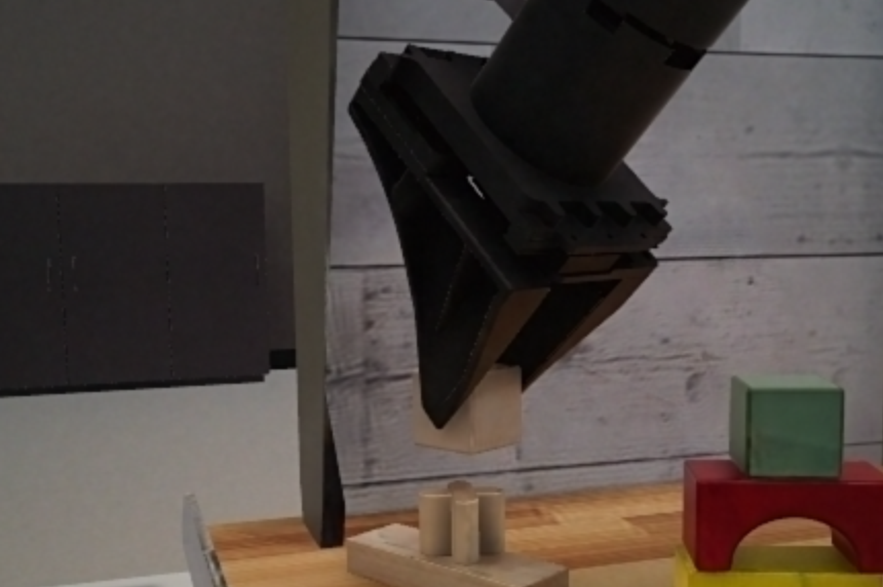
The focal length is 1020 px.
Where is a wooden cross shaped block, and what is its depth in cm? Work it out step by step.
Pixel: (465, 532)
Opposite edges: (418, 523), (504, 523)
Apparent span = 504 − 418 = 86 px
Physical span ≈ 3.3 cm
Depth = focal length × physical span / apparent span = 1020 × 3.3 / 86 = 39.1 cm
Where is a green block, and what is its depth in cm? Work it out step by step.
Pixel: (787, 427)
Opposite edges: (729, 427), (843, 427)
Apparent span = 843 − 729 = 114 px
Physical span ≈ 3.6 cm
Depth = focal length × physical span / apparent span = 1020 × 3.6 / 114 = 32.2 cm
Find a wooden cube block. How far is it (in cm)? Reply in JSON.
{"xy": [485, 423], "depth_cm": 37.4}
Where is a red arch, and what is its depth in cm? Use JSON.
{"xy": [871, 526], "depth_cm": 31.4}
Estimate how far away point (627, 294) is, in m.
0.372
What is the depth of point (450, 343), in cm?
36.4
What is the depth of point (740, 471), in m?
0.329
